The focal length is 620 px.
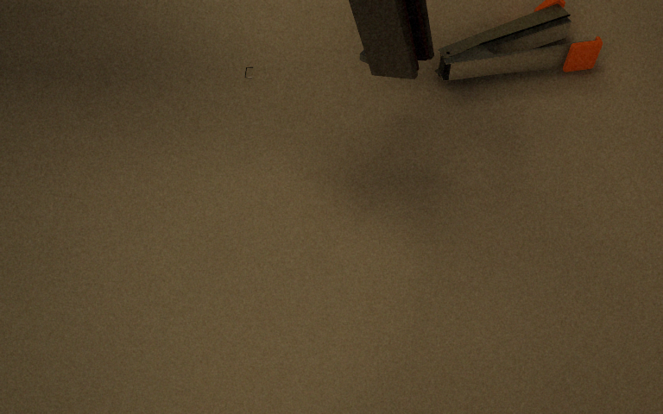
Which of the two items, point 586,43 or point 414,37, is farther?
point 586,43

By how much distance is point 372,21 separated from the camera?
0.282 meters

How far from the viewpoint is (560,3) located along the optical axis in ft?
1.234

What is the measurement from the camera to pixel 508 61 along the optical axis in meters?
0.354

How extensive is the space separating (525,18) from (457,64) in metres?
0.058

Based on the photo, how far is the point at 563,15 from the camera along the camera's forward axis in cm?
37.0

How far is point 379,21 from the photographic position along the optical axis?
0.280m

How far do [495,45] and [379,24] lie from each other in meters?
0.105

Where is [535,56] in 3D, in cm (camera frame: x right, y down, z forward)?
(11.6, -8.6, 35.5)

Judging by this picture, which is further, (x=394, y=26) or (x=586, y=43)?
(x=586, y=43)

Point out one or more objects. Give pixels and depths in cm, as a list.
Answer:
- silver stapler [523,35]: 36.2 cm

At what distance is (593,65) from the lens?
36.5cm

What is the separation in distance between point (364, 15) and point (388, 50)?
0.065 ft

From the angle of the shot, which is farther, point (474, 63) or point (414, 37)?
point (474, 63)

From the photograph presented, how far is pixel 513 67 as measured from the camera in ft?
1.176

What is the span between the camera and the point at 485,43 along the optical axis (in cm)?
35.6

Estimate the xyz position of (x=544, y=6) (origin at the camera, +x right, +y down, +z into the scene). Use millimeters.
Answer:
(128, -121, 374)

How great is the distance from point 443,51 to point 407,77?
6.7 cm
